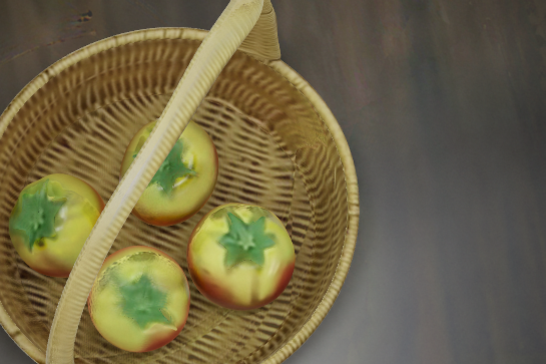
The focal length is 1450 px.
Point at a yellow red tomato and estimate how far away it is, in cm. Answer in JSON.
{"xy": [247, 253], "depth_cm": 94.8}
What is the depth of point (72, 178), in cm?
96.6
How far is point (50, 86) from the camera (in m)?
0.962
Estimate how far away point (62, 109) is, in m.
1.005
